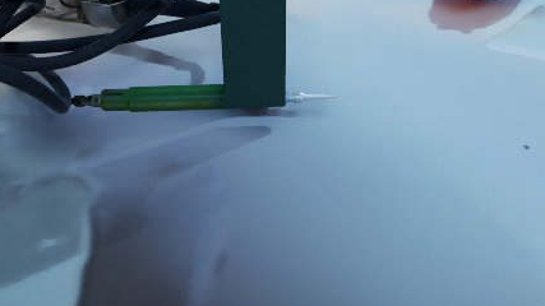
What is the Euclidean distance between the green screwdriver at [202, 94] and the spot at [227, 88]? 2.0 cm
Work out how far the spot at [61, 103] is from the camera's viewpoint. 20.4 cm
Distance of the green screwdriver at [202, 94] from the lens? 25.3 cm
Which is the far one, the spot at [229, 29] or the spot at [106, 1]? the spot at [106, 1]
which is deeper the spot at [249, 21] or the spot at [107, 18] the spot at [107, 18]
